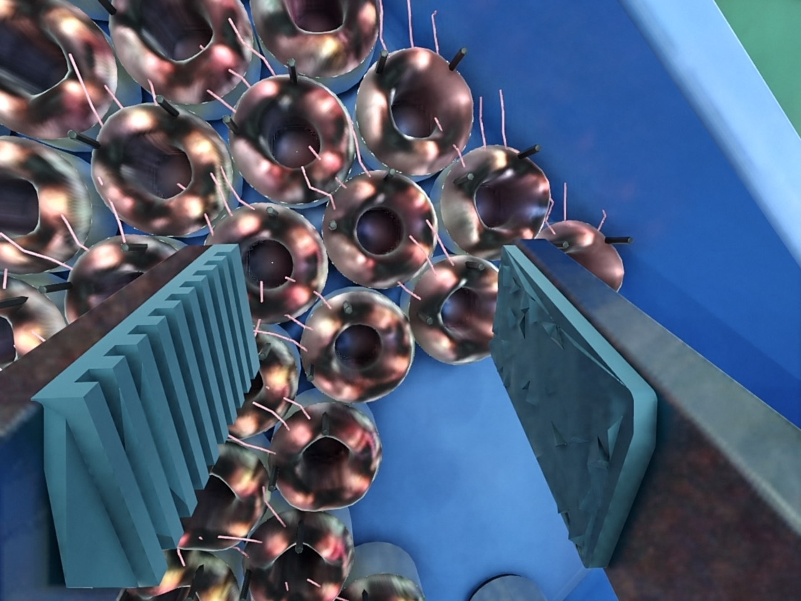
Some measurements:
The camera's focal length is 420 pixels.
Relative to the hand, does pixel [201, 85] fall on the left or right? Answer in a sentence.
Relative to the end effector, pixel [201, 85] falls on the left.
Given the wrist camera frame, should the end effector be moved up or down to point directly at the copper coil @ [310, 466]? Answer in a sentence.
In this camera frame, the fingers aim at the copper coil @ [310, 466] once they move down.
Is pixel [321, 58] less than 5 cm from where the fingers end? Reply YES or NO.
NO.
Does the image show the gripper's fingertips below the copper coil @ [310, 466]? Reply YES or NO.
NO.
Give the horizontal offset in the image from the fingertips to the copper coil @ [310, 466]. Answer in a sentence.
The lateral shift required before the jaws line up with the copper coil @ [310, 466] is 2.3 cm to the left.
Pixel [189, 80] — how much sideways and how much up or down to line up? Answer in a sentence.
Pointing the fingers straight at pixel [189, 80] calls for a shift of 4.6 cm to the left and 3.8 cm up.
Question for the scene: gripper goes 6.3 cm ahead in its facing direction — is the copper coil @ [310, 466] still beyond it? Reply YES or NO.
NO.
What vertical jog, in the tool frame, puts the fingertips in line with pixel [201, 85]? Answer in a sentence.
Aligning the fingers with pixel [201, 85], as seen in the wrist camera, takes a vertical move of 3.7 cm up.
